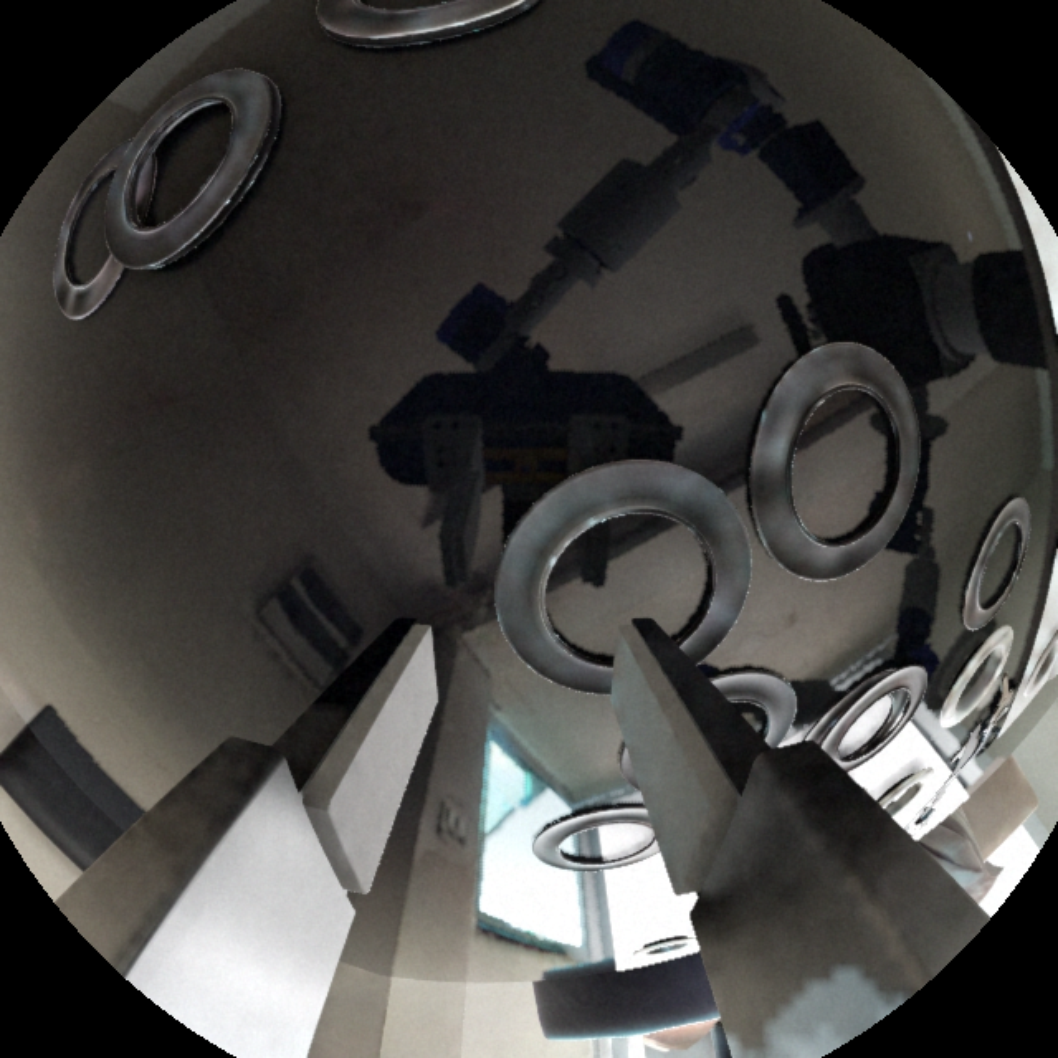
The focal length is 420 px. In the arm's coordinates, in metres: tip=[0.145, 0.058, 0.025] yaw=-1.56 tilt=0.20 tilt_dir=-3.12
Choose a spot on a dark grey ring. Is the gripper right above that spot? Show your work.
Dark grey ring: at (974, 617)
Going straight down, the gripper lands at: (524, 606)
Offset right in the picture ≈ 0.206 m
Offset up in the picture ≈ -0.024 m
Picture right, in the arm's axes = (cos(yaw), sin(yaw)) = (cos(-1.56), sin(-1.56)) = (0.011, -1.000)
Picture up, in the arm's axes = (-sin(yaw), cos(yaw)) = (1.000, 0.011)
Move = offset right * picture right + offset up * picture up = 0.206 * (0.011, -1.000) + (-0.024) * (1.000, 0.011) = (-0.022, -0.206) m
Goal = tip + move = (0.145, 0.058) + (-0.022, -0.206) = (0.123, -0.148) m
Length of the move = sqrt((-0.022)^2 + (-0.206)^2) = 0.207 m
Lined up (within 0.02 m)? 0.207 >= 0.02, so no
